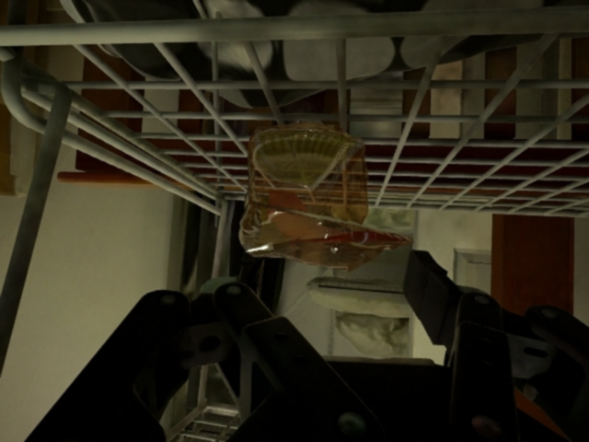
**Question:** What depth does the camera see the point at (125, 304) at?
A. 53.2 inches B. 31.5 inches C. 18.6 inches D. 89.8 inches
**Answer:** A

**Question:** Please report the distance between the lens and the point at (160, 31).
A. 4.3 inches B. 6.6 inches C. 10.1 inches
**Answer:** A

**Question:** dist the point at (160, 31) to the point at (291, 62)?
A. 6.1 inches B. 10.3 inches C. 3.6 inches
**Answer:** B

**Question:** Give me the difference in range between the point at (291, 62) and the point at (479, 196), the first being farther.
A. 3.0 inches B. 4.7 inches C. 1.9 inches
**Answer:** A

